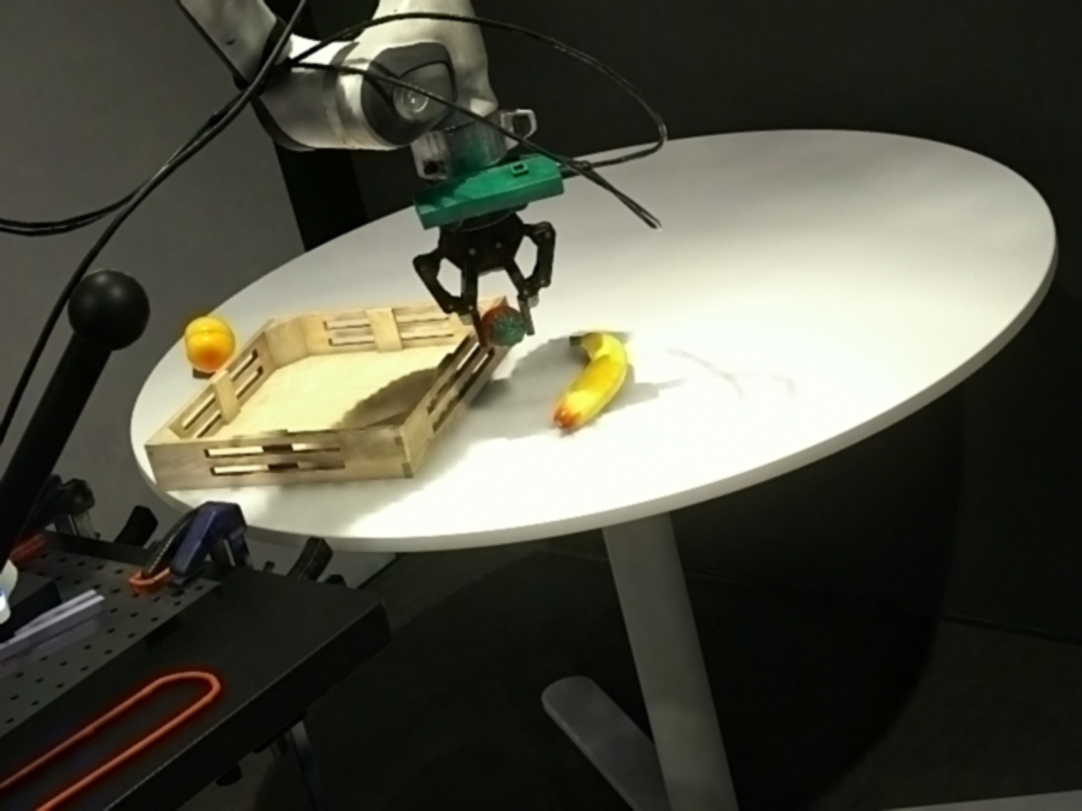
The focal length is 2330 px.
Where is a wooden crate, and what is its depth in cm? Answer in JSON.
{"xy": [395, 399], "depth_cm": 237.8}
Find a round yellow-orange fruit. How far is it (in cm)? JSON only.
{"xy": [214, 341], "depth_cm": 254.6}
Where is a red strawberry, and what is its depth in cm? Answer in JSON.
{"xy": [496, 330], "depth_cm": 222.7}
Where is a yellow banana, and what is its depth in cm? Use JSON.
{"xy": [596, 375], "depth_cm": 224.0}
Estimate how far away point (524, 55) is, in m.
3.208
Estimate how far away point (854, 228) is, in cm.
252.5
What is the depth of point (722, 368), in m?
2.273
